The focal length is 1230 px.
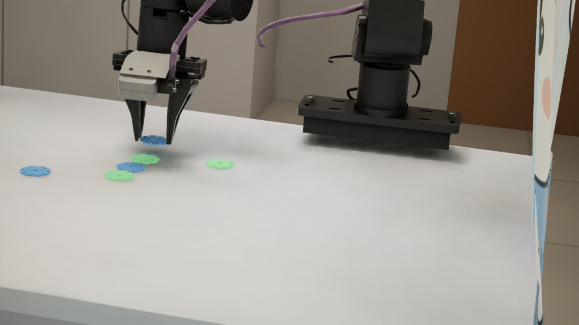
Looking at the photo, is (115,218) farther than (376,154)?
No

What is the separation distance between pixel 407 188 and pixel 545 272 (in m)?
1.883

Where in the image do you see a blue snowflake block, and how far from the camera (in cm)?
(156, 140), 144.3 cm

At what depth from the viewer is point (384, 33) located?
1.442m

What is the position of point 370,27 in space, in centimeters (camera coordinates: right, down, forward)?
(9.5, -15.9, 144.0)

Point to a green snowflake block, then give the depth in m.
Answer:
[227,163], 1.420 m

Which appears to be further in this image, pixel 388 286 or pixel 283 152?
pixel 283 152

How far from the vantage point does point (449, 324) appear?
1047 millimetres

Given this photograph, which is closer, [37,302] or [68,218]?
[37,302]

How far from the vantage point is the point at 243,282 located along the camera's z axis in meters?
1.098

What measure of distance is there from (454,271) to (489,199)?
0.231 meters

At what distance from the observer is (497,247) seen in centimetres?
123.1

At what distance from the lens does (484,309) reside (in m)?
1.083

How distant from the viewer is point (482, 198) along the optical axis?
137.7 cm

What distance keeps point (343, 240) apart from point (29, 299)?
326 mm

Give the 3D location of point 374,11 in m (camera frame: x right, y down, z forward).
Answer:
(0.099, -0.177, 1.440)

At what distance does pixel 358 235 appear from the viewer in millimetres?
1236

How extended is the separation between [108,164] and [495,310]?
509mm

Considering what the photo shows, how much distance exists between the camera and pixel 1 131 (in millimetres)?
1480
